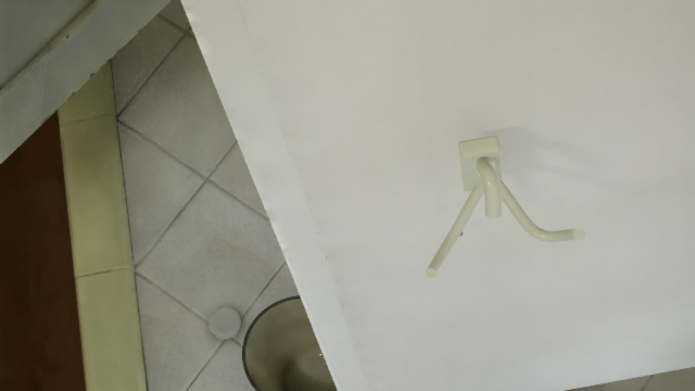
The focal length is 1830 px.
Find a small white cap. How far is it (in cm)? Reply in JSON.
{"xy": [228, 327], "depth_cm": 164.2}
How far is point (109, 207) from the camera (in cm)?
169.1
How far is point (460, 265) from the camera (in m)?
0.968
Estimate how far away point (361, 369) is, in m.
1.116
